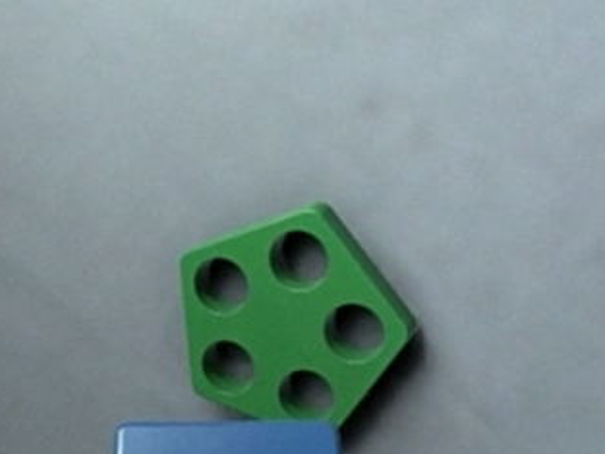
For this image, is pixel [602, 306] less than 400 mm away from the camera?
yep

Distance of pixel [343, 199] from the lens in millimeters?
about 190 mm

Give an estimate of the distance between pixel [271, 406] and the green pentagon at [277, 300]. Answer in millimeters.
about 25 mm

Please report the distance between the lens and the green pentagon at [277, 300]. Answer in millimeters.
about 189 mm

Next, the distance between pixel [227, 93] and pixel [343, 199]. Answer in millimeters.
about 34 mm

What is the distance between pixel [217, 141] and pixel [602, 306], measured point to point in millimeters?
about 85 mm

Compute the depth of pixel [174, 437] in camera coordinates. Answer in millimeters.
about 108 mm

